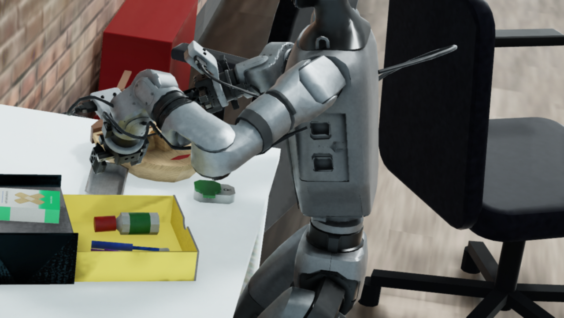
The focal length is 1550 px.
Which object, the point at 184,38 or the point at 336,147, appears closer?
the point at 336,147

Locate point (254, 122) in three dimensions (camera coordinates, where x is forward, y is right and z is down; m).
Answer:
(2.187, -0.040, -0.052)

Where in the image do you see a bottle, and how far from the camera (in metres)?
[148, 223], 2.379 metres

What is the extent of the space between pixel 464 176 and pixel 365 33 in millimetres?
1081

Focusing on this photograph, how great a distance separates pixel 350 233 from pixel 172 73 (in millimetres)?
1589

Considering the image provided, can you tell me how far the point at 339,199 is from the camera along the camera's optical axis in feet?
7.95

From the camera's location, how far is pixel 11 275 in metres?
2.20

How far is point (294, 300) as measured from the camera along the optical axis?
2427 mm

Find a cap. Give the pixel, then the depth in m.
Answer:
[108,224], 2.367 m

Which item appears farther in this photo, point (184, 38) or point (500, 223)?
point (184, 38)

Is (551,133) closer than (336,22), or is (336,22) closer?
(336,22)

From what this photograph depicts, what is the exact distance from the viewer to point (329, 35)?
7.688 feet

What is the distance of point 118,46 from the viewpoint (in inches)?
154.00

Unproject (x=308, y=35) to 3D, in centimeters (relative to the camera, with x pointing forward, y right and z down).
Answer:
(236.9, 4.1, -18.9)

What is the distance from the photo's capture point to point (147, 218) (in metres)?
2.38

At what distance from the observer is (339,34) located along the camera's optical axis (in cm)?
234.3

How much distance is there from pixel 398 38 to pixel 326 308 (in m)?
1.28

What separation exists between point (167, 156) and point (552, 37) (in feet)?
5.30

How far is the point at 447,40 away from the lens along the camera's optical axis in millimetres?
3374
